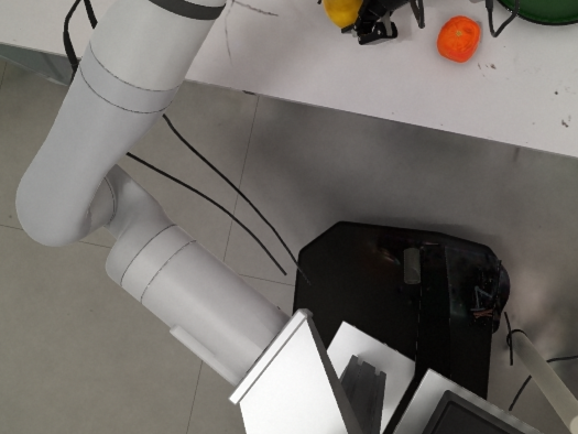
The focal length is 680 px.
How much is the width of the orange fruit? Tell me briefly.

5.9 cm or so.

